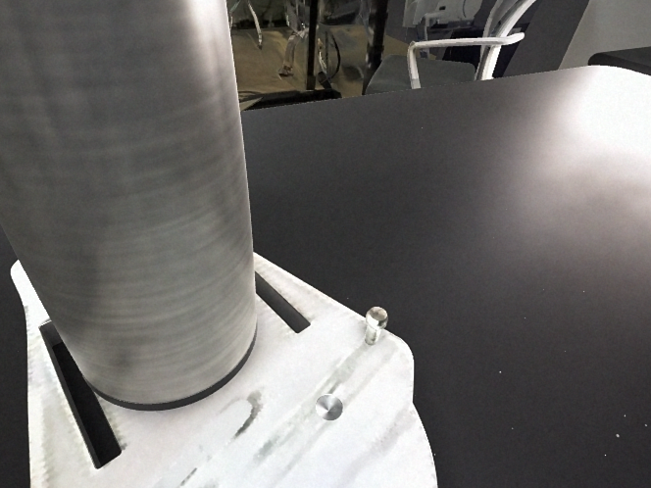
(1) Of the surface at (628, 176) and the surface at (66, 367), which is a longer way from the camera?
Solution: the surface at (628, 176)
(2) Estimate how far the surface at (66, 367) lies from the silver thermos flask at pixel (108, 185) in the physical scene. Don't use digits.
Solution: one hundred sixty-four millimetres
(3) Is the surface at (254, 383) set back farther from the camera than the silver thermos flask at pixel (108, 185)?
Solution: yes
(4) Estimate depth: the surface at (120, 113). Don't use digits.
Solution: ninety-three millimetres
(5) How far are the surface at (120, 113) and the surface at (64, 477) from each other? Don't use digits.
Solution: one hundred fifty-four millimetres
